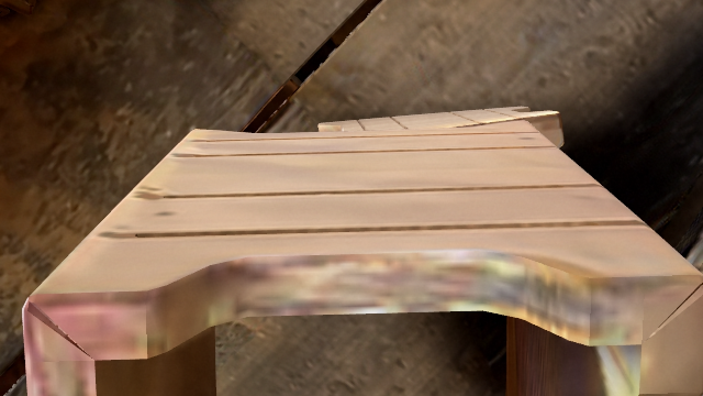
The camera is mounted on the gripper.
**Which is farther out, the surface at (543, 182) or the surface at (545, 21)?**
the surface at (545, 21)

**How far into the scene is the surface at (488, 238), counting from the camera?**
7.4 centimetres

**Judging from the image, how far is the surface at (364, 106) from the surface at (168, 367)?**
29.8 centimetres

